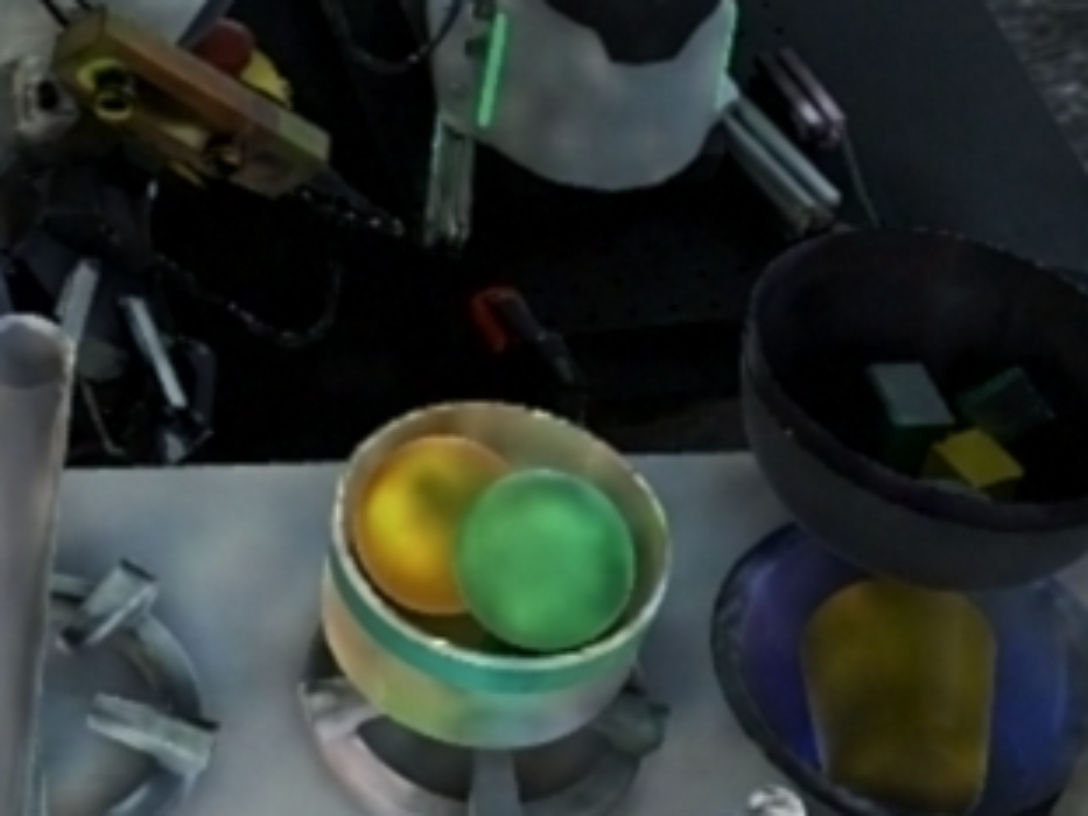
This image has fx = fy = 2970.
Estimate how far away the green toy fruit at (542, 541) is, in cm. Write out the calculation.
True span ≈ 6.3 cm
Endpoints: (542, 470), (542, 651)
Span in the image = 651 − 470 = 181 px
Distance = focal length × true span ÷ span in the image = 2970 × 6.3 ÷ 181 = 103.4 cm
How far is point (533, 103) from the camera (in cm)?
172.5
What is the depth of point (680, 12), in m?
1.669
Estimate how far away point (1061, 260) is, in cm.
180.7
